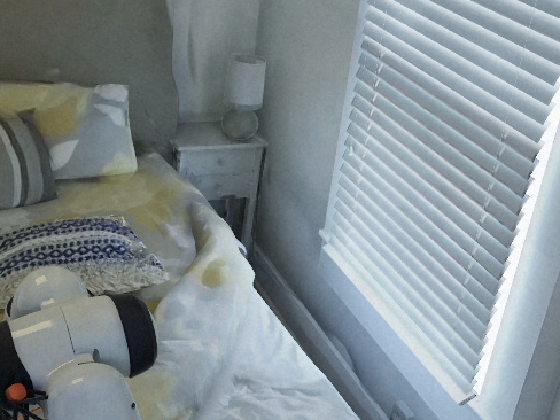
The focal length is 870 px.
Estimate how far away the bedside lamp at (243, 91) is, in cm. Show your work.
Physical size: about 34.5 cm
Edges: (238, 139), (248, 53)
Size in pixels = sqrt((248 - 238)^2 + (139 - 53)^2) = 87 px
Distance = focal length * physical size / size in pixels = 870 * 34.5 / 87 = 345.0 cm
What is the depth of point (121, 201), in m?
2.843
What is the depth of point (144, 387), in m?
1.879
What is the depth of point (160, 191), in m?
2.915
